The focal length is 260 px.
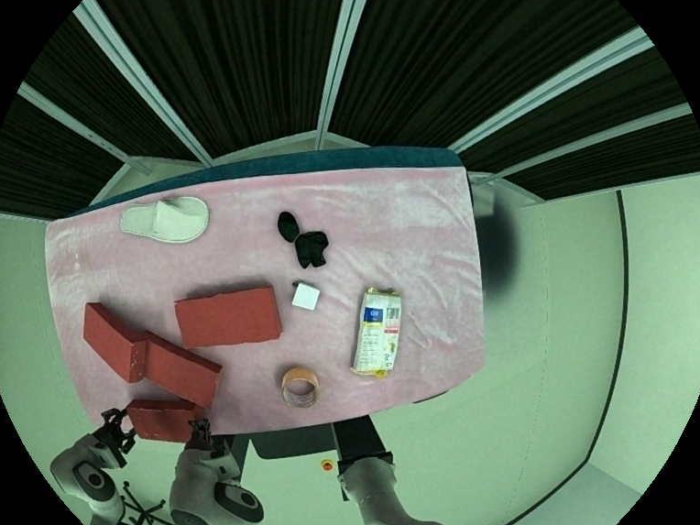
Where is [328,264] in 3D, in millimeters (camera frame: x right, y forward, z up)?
(-51, 605, -4)

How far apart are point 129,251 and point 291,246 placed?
17.78 inches

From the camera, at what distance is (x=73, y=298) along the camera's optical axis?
1.492ft

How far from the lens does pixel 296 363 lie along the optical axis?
59.4 cm

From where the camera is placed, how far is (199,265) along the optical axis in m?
0.546

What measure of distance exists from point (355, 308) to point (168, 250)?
49.1cm

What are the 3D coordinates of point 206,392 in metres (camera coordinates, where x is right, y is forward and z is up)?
(-0.348, 0.503, -0.316)

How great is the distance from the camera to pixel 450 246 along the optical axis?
0.666 m

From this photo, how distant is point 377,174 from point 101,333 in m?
0.835

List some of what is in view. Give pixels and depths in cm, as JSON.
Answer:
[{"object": "slipper", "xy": [162, 223], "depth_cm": 50.4}, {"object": "red brick", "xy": [180, 367], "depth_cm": 49.1}, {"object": "tape roll", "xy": [295, 372], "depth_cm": 56.7}]

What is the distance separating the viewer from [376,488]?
49.9 centimetres

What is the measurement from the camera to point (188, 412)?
0.482 metres

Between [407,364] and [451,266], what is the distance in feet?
0.959

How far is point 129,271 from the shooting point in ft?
1.653

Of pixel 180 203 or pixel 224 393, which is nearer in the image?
pixel 180 203

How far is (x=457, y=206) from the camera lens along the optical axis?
2.198 feet

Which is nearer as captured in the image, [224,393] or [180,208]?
[180,208]
